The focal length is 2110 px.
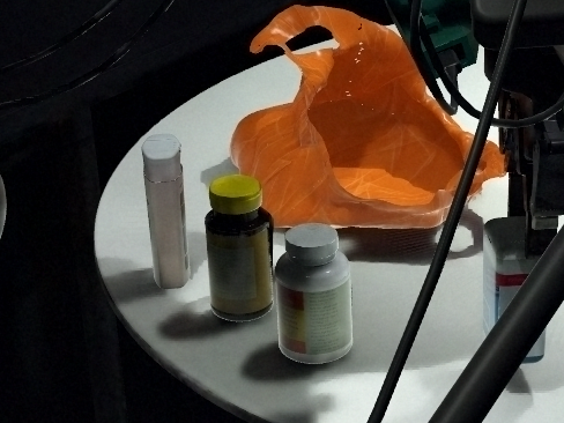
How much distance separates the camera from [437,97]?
1243mm

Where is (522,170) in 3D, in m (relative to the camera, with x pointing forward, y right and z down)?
(1.437, 0.164, -0.028)

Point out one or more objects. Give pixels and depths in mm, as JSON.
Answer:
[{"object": "yellow lidded bottle", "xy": [247, 279], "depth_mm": 1616}, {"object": "white bottle", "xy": [319, 305], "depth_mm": 1548}]

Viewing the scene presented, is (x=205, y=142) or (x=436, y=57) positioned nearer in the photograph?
(x=436, y=57)

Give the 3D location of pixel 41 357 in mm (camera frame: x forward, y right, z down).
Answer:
(2754, -314, 191)

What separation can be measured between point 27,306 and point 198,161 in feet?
2.910

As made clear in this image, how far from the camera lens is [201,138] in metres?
1.943

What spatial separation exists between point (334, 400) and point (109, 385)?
4.001 ft

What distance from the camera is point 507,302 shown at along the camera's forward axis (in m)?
1.482

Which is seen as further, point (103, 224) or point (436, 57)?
point (103, 224)

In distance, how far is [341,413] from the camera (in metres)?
1.512

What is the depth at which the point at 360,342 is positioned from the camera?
160.0 cm

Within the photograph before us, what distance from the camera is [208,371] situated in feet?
5.157

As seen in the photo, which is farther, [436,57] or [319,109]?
[319,109]

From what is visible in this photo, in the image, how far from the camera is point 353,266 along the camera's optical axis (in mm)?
1709

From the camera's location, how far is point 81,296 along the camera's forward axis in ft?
8.655

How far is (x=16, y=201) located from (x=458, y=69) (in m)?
1.406
